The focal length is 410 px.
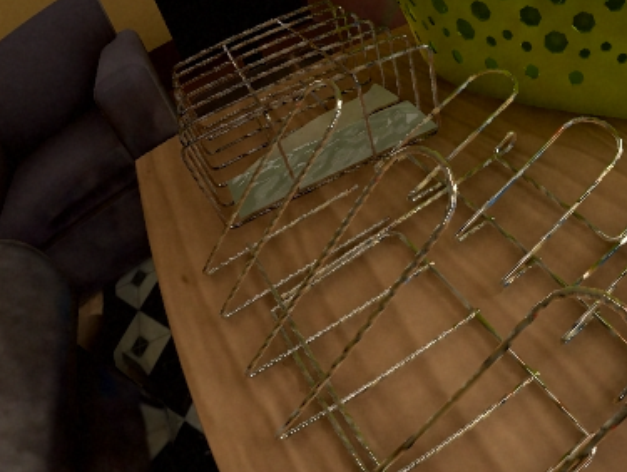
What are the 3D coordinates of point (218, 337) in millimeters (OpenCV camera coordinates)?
(-42, 43, 172)

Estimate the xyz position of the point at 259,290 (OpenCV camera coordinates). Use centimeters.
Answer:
(-2.4, 2.4, 18.3)

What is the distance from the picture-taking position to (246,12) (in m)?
1.031

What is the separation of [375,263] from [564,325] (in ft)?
0.266

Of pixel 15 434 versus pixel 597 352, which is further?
pixel 15 434

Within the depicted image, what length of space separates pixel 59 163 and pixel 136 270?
18.02 inches

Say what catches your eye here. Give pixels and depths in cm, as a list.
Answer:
- metal wire rack (514, 275): 14.5 cm
- silver wire basket (261, 109): 17.4 cm
- silver wire rack (505, 343): 8.0 cm

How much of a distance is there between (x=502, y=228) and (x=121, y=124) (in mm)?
1153

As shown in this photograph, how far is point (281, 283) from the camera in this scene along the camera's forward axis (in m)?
0.178

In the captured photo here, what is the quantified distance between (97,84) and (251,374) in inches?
44.88

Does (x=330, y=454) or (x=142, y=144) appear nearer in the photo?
(x=330, y=454)

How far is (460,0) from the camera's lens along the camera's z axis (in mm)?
178

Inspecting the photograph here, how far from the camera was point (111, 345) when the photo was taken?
3.835 feet

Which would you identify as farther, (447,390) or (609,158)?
(609,158)

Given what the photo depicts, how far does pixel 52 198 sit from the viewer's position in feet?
3.582

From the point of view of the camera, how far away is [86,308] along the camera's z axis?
4.321 feet

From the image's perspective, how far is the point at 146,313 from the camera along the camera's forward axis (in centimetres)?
121.0

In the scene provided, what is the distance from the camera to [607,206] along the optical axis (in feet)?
0.500
